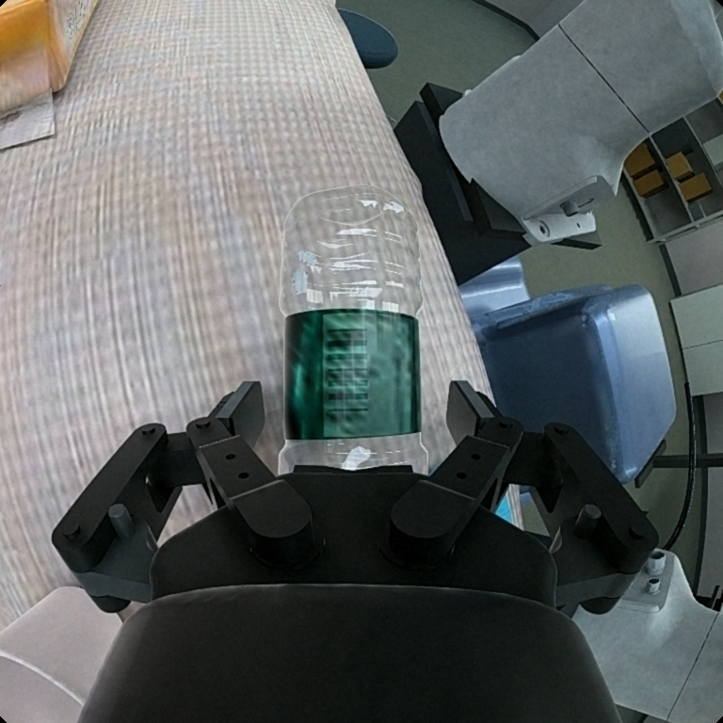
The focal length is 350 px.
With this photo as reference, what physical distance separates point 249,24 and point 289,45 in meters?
0.055

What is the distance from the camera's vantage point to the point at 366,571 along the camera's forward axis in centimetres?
5.5

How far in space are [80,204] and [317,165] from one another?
15.5 centimetres

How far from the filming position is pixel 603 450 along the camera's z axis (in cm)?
28.6

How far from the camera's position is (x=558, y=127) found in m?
0.178

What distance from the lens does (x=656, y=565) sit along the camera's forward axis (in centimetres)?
21.9

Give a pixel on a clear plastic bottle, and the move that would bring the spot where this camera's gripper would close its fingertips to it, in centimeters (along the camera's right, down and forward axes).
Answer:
[354,398], offset (0.0, -0.3, -3.1)

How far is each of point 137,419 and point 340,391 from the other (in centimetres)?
10.6

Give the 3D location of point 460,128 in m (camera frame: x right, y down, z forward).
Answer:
(0.081, -0.190, 0.233)

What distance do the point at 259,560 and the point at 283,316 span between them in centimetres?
14.3

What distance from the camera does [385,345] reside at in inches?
5.03

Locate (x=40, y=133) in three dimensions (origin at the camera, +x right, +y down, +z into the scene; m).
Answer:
(-0.220, -0.156, 0.128)

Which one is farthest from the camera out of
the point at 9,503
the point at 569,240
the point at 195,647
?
the point at 569,240

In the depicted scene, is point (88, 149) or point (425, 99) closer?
point (88, 149)

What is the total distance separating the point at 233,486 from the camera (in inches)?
2.70

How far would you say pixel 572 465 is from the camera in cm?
8.0

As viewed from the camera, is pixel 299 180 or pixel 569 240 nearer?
pixel 299 180

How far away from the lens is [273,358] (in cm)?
17.8
